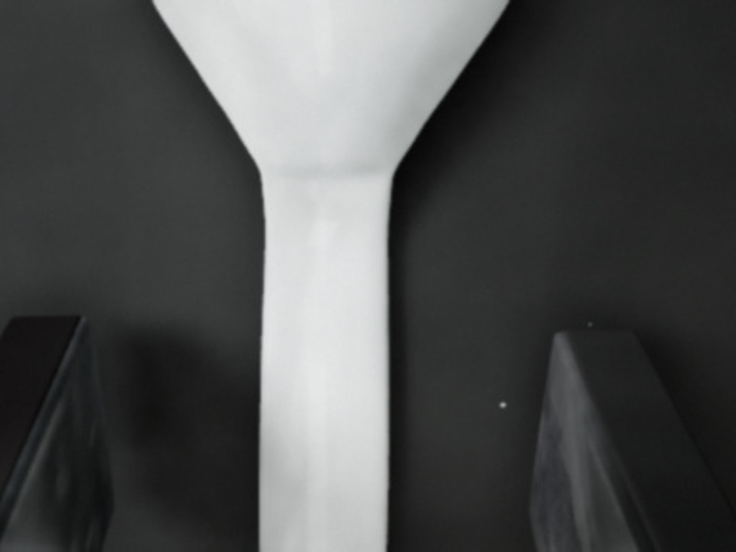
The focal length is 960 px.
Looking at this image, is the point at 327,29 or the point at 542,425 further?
the point at 542,425

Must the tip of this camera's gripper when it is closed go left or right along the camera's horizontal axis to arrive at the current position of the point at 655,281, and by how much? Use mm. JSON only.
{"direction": "right", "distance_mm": 30}

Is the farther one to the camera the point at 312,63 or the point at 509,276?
the point at 509,276

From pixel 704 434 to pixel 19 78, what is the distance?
0.072 m

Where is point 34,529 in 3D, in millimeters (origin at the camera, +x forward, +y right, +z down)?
(64, -23, 17)

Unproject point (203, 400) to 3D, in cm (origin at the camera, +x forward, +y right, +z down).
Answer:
(9.3, -1.6, 1.2)

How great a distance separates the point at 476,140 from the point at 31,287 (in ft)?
0.139

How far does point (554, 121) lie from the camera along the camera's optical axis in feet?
0.263

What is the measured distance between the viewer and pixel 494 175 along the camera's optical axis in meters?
0.082

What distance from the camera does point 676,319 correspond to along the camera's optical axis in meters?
0.090

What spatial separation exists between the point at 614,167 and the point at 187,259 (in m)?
0.038

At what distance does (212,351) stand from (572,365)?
0.111 ft

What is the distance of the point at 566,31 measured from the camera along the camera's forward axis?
0.251ft

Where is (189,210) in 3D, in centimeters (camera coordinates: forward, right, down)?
(8.3, -1.6, -0.6)

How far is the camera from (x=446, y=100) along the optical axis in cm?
7.9

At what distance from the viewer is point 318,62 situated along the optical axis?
0.066 metres

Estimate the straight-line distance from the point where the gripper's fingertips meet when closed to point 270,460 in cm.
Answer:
0.9

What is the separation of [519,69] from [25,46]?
0.131ft

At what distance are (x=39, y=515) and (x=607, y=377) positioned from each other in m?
0.043

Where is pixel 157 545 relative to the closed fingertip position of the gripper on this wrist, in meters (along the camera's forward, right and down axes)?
(0.014, -0.019, 0.016)

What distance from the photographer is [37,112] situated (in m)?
0.079

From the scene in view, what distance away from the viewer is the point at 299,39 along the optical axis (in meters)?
0.064

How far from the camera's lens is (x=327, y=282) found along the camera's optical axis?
0.083m

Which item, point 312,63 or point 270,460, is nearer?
point 312,63
